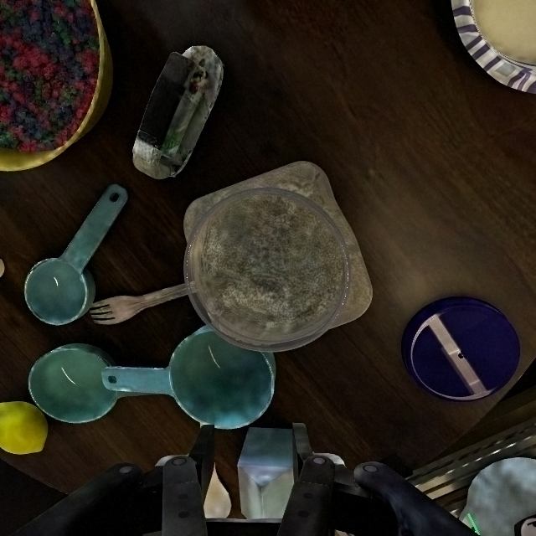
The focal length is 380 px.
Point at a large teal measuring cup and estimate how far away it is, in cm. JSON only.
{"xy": [222, 395], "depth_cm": 36.7}
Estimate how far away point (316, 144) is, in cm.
32.3
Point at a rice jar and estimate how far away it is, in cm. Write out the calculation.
Pixel: (260, 230)
Edges: (240, 181), (302, 346)
Apparent span = √((302 - 240)² + (346 - 181)²) = 176 px
Real span ≈ 9.5 cm
Depth = focal length · real span / apparent span = 380 · 9.5 / 176 = 20.5 cm
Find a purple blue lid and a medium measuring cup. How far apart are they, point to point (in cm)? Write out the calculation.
Purple blue lid: pixel (460, 363), depth ≈ 32.9 cm
Medium measuring cup: pixel (77, 374), depth ≈ 40.0 cm
Difference across the image ≈ 36.5 cm
Depth difference = 40.0 - 32.9 = 7.1 cm
Straight-line distance = √(difference across the image² + depth difference²) = √(36.5² + 7.1²) = 37.2 cm
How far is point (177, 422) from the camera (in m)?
0.405
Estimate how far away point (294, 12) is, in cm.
30.4
